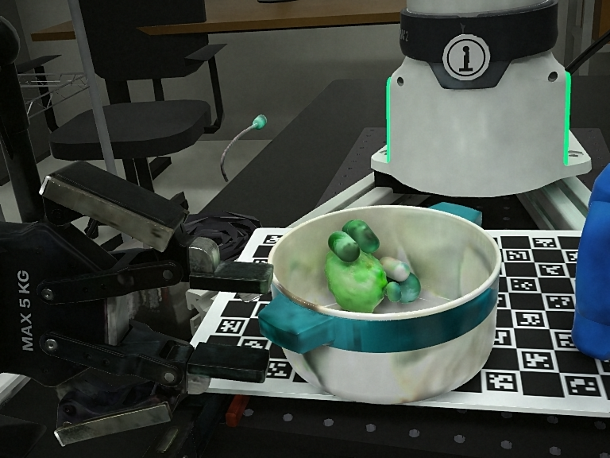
Need the farther of the green toy near column 365, row 285 and the spot at pixel column 558, row 146 from the camera. Answer in JSON. -> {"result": "spot at pixel column 558, row 146"}
From where this photo was taken, how far away is the spot at pixel column 276, row 226, in m? Roughly is fine. Answer in JSON. -> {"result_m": 0.70}
Depth estimate for the spot at pixel column 401, row 367, please. Give it in m. Roughly is fine. Answer in JSON. -> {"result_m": 0.33}
